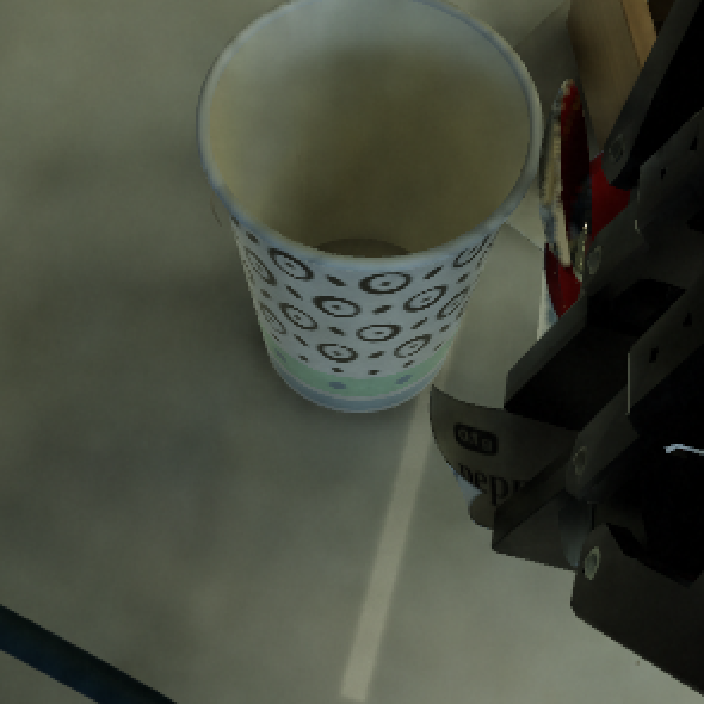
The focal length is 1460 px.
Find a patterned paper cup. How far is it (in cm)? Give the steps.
Position in the image: (366, 275)
Edges: (195, 111), (488, 254)
Size in pixels = √((488 − 195)² + (254 − 111)²) = 326 px
True size ≈ 8.3 cm
Depth = focal length × true size / size in pixels = 1460 × 8.3 / 326 = 37.2 cm
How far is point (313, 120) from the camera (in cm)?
42.6
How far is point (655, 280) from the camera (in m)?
0.234
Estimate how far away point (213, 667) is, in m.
0.415
